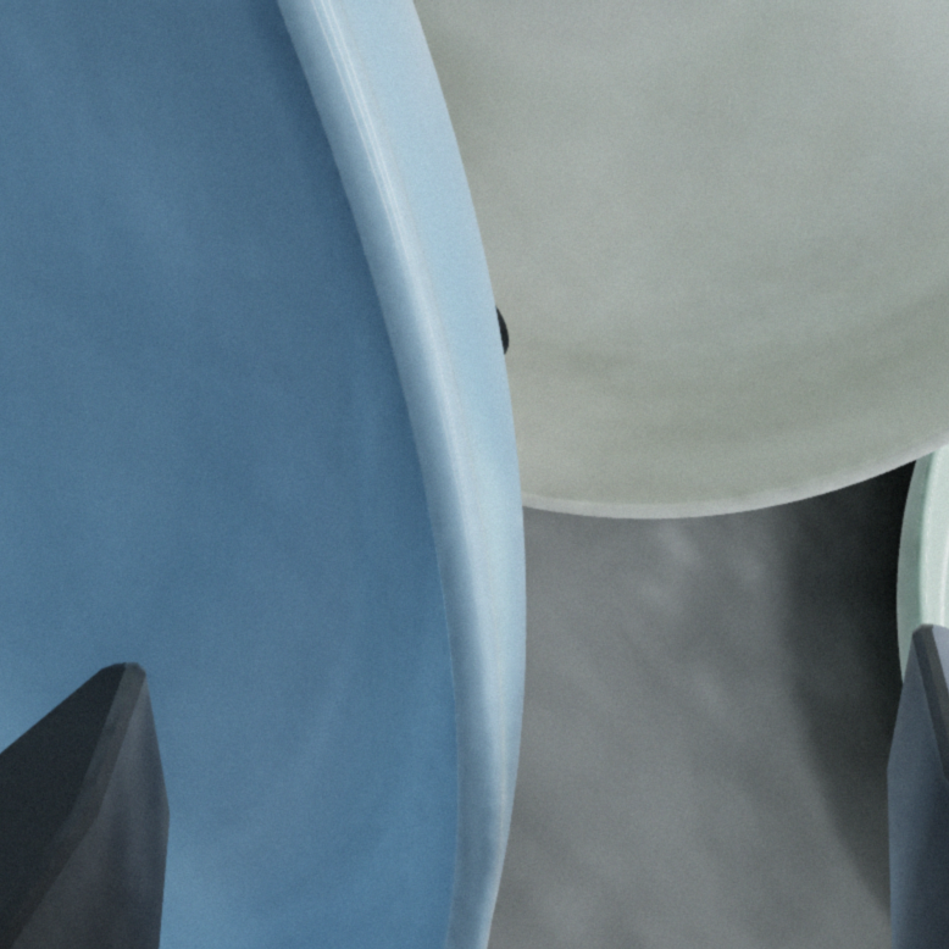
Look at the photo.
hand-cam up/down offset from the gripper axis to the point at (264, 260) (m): up: 0.015
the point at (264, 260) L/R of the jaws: left
